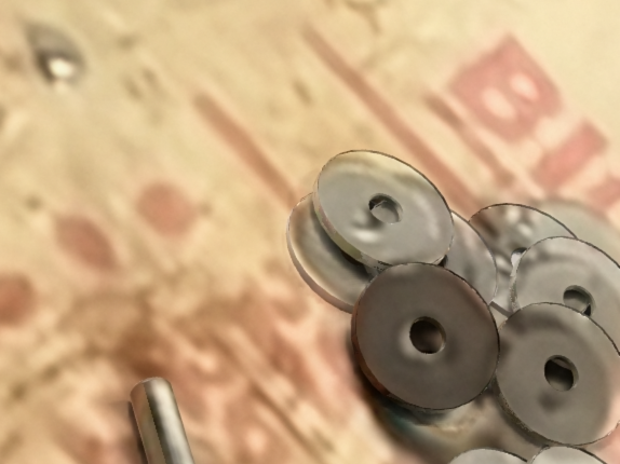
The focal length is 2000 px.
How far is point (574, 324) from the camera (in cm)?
37.6
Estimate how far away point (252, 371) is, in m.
0.347
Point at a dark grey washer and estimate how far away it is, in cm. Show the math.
Pixel: (374, 329)
Endpoints: (369, 282), (481, 393)
Apparent size = sqrt((481 - 369)**2 + (393 - 282)**2) = 158 px
True size ~ 2.8 cm
Distance = focal length * true size / apparent size = 2000 * 2.8 / 158 = 35.4 cm
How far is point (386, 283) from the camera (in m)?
0.362
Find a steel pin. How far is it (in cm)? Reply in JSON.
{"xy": [161, 441], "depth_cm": 32.1}
